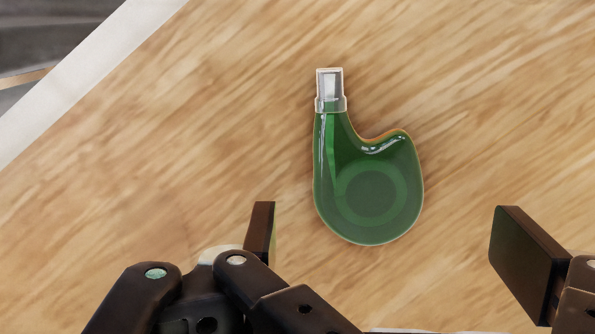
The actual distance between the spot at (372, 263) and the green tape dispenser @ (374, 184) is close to 2.1 in.
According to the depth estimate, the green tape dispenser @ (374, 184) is 8.3 in from the camera.
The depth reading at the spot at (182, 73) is 8.4 in.
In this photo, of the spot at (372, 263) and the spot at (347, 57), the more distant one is the spot at (372, 263).
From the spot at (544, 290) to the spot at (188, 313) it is 3.7 in.
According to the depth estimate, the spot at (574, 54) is 8.2 in from the camera.
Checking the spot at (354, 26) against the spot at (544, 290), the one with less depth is the spot at (544, 290).
